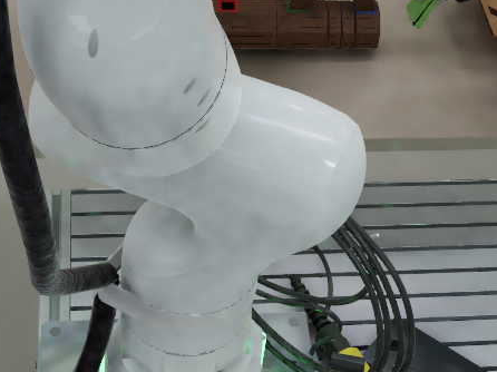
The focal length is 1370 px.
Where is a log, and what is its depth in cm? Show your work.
Location: (344, 27)
Edge pixels: (276, 23), (379, 23)
Span in pixels = 379 − 276 = 103 px
Physical span ≈ 10.6 cm
Depth = focal length × physical span / span in pixels = 1370 × 10.6 / 103 = 141.0 cm
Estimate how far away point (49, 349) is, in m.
1.267
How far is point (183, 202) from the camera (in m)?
0.986
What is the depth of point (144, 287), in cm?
106.8
